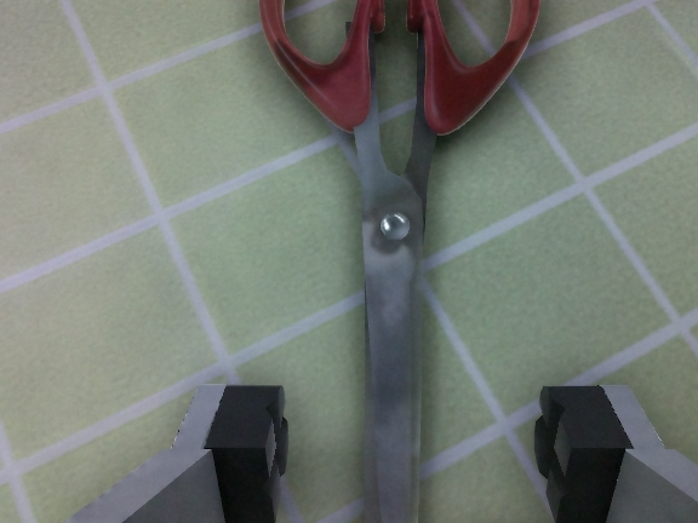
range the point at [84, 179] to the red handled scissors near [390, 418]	9.2cm
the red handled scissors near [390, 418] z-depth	11.8cm
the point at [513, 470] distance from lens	11.9cm
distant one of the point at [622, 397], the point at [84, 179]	the point at [84, 179]
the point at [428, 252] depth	13.4cm
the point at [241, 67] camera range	15.2cm
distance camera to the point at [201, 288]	13.2cm
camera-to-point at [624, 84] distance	14.7cm
